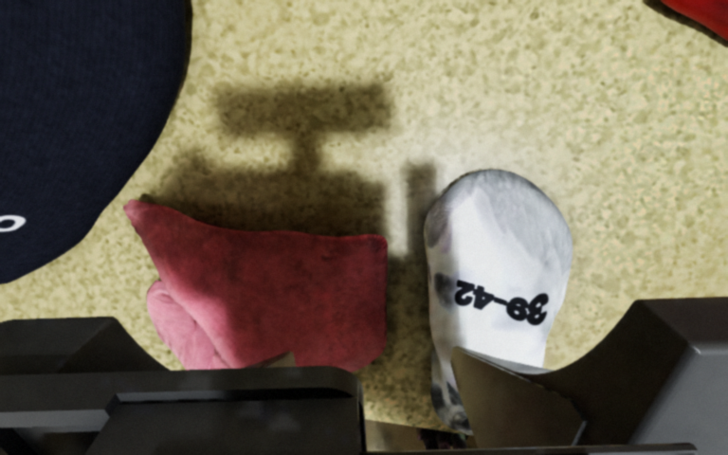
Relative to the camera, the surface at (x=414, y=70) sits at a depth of 191 millimeters.
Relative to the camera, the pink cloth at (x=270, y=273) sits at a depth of 183 millimeters.
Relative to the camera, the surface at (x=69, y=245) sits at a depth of 221 millimeters.
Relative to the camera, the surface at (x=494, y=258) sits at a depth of 176 millimeters.
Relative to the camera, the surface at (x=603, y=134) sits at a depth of 189 millimeters.
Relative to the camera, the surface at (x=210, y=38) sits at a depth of 197 millimeters.
